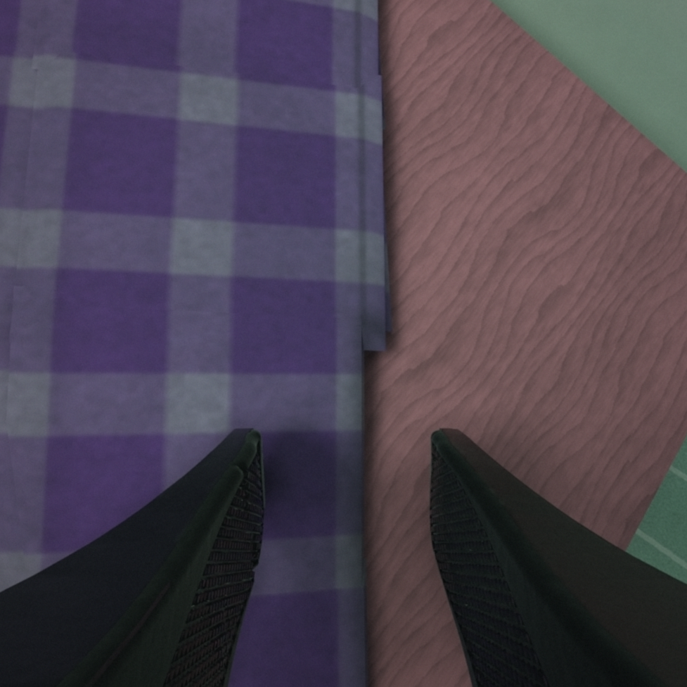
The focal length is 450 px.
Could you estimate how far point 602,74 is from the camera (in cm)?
17.9

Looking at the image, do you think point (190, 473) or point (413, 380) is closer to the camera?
point (190, 473)

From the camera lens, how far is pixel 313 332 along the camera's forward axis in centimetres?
11.4

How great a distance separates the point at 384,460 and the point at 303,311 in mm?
46

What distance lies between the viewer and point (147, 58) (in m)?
0.115

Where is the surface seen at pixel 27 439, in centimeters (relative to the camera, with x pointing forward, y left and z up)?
(10.0, 7.1, -2.1)

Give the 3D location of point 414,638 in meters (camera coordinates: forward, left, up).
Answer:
(0.116, -0.018, -0.076)

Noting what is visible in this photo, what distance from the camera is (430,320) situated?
0.425 ft

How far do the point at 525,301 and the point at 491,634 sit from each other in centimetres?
9.6

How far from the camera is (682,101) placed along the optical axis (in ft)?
0.560

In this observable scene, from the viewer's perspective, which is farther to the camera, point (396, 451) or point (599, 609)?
point (396, 451)

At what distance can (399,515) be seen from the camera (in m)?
0.120

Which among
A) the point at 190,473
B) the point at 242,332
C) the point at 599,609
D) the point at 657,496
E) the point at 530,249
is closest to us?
the point at 599,609

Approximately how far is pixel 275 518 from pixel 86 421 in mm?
49

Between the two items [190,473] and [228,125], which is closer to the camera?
[190,473]

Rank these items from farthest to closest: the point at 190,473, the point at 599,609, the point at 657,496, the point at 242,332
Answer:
1. the point at 657,496
2. the point at 242,332
3. the point at 190,473
4. the point at 599,609

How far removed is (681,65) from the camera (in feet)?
0.528

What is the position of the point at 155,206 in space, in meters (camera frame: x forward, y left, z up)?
(0.111, 0.046, 0.034)

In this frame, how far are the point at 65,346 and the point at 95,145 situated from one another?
0.164 ft

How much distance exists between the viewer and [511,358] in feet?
0.435

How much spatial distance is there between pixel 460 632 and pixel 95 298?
103 mm

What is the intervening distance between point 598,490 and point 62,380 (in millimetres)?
146

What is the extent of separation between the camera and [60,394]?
102mm
